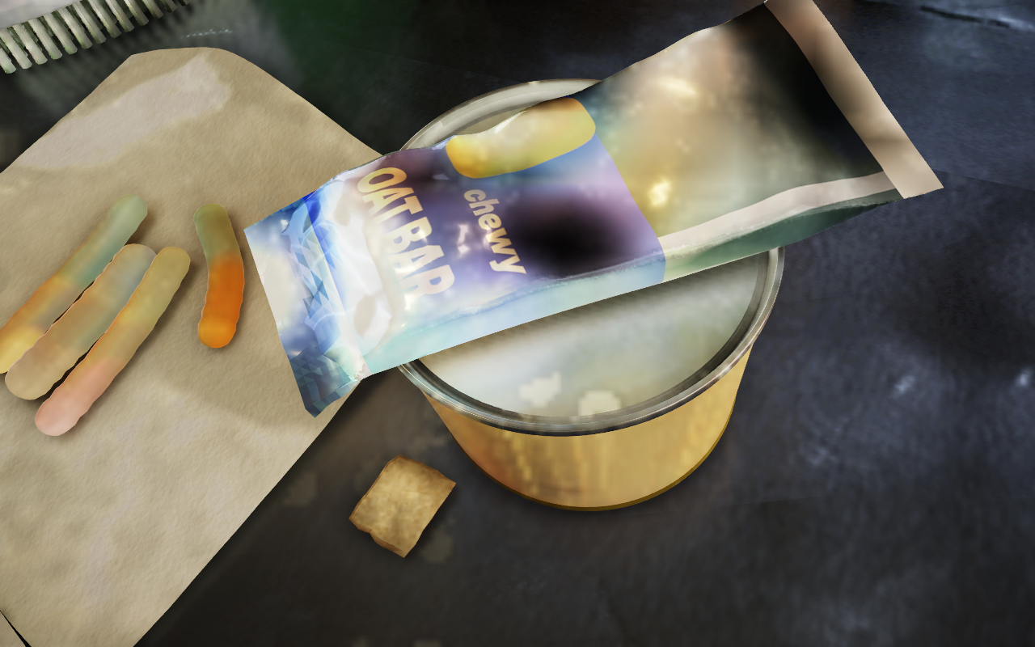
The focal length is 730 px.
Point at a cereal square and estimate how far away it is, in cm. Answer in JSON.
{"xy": [397, 523], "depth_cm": 18.1}
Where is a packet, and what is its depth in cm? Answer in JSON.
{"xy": [372, 260], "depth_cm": 13.0}
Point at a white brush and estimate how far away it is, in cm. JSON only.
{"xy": [29, 12], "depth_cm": 26.7}
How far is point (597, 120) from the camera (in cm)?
13.7
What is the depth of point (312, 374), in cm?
13.4
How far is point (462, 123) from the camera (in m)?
0.167
